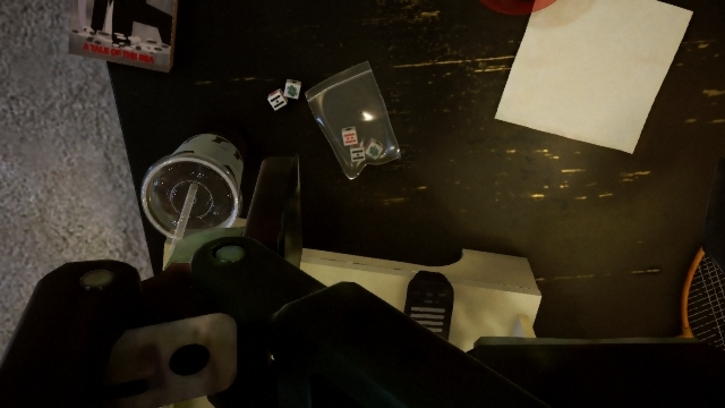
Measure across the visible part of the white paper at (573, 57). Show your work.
True size ≈ 16.5 cm
Endpoints: (522, 40), (660, 87)
Size in pixels = √((660 − 522)² + (87 − 40)²) = 146 px
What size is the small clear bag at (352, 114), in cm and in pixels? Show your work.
True size ≈ 10.9 cm
Endpoints: (334, 74), (375, 164)
Size in pixels = √((375 − 334)² + (164 − 74)²) = 99 px
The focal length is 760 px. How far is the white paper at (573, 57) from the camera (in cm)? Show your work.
Distance from the camera = focal length × true size ÷ size in pixels = 760 × 16.5 ÷ 146 = 85.9 cm
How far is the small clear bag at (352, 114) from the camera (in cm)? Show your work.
Distance from the camera = focal length × true size ÷ size in pixels = 760 × 10.9 ÷ 99 = 83.7 cm
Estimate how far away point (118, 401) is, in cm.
10.9
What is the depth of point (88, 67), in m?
1.214
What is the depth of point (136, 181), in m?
0.870
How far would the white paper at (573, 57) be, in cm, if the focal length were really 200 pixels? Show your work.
Distance from the camera = focal length × true size ÷ size in pixels = 200 × 16.5 ÷ 146 = 22.6 cm
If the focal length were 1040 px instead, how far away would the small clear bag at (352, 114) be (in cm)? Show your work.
Distance from the camera = focal length × true size ÷ size in pixels = 1040 × 10.9 ÷ 99 = 114.5 cm
